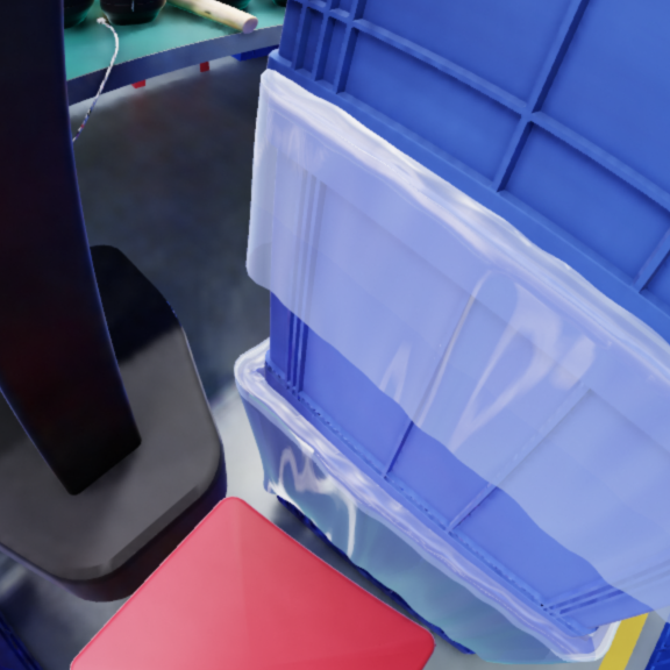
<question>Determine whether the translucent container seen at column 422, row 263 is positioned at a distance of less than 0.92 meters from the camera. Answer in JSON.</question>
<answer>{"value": true}</answer>
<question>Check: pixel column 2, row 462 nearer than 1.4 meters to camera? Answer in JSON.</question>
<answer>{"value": true}</answer>
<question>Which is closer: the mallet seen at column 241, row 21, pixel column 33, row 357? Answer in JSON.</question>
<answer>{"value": "pixel column 33, row 357"}</answer>
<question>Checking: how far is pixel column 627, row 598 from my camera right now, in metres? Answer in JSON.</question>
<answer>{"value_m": 0.440}</answer>
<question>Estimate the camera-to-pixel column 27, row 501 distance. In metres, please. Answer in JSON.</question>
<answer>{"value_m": 0.696}</answer>
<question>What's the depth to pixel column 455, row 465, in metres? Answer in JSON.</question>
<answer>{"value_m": 0.530}</answer>
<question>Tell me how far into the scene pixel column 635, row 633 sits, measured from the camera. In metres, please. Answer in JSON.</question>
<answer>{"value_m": 0.919}</answer>
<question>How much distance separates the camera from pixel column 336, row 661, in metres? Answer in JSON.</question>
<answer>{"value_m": 0.481}</answer>
